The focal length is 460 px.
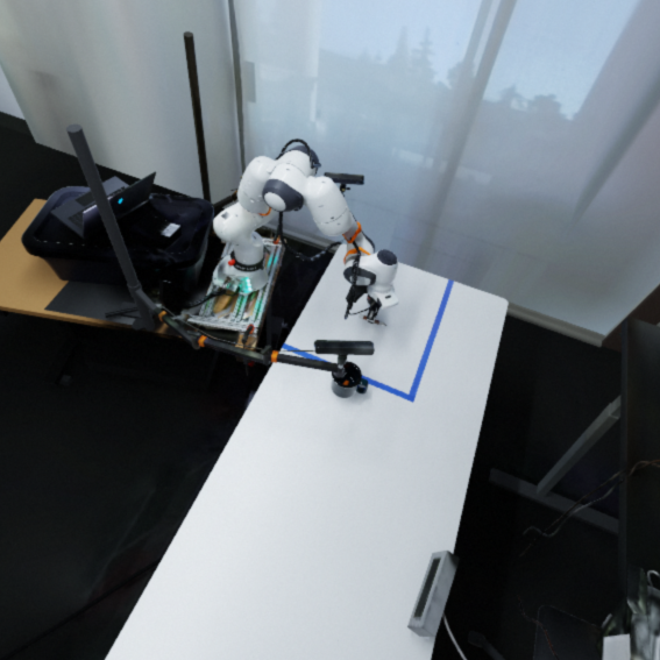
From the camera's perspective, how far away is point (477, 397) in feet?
5.565

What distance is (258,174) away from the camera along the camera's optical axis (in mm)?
1344

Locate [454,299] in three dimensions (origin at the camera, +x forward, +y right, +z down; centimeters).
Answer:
(195.4, 52.2, -12.8)

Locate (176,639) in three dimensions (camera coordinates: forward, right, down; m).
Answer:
(1.205, -0.395, 0.796)

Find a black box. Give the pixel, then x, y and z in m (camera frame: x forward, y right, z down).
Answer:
[158, 228], at (1.719, -0.643, -0.381)

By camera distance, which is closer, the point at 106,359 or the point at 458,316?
the point at 458,316

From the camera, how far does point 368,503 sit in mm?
1446

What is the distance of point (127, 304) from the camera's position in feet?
5.925

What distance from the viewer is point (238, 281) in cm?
180.2

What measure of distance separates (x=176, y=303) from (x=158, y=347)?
0.640 metres

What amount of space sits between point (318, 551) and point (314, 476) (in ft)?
0.700

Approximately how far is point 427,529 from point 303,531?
1.231ft

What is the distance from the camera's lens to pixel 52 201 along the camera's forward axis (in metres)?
1.809

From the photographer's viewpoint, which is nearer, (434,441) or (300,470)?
(300,470)

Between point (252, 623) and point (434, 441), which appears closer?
point (252, 623)

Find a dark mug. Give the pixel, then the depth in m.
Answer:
(343, 392), 1.605 m

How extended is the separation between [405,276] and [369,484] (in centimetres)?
91.4

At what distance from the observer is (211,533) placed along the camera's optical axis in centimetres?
135.4

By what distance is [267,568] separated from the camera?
4.323 feet
